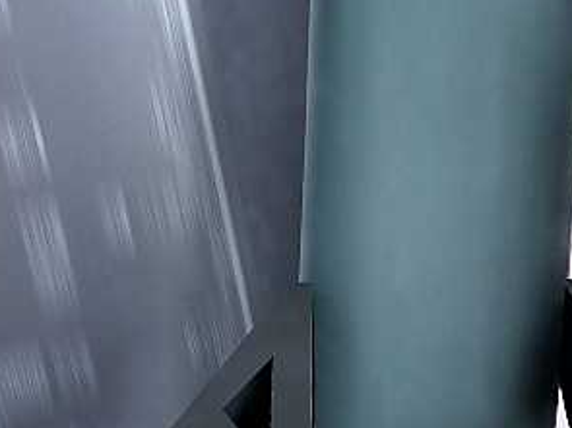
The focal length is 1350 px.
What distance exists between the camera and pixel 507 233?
0.271 feet

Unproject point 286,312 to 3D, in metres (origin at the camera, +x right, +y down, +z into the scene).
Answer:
(0.000, 0.006, 0.083)

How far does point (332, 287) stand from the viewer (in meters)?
0.086

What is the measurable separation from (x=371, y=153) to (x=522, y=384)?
0.68 inches

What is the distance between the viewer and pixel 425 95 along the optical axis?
0.266ft

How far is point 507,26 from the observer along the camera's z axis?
8.0 centimetres

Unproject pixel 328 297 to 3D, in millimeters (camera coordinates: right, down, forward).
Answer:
(3, 5, 86)

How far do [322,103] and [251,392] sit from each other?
0.020m

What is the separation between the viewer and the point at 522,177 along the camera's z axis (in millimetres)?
82

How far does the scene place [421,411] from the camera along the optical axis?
84mm

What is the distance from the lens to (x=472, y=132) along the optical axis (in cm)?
8.1

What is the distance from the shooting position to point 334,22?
84 millimetres

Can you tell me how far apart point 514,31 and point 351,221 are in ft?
0.049

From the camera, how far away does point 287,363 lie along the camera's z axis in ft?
0.254

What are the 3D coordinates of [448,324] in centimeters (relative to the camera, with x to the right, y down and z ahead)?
(1.0, 0.7, 8.3)
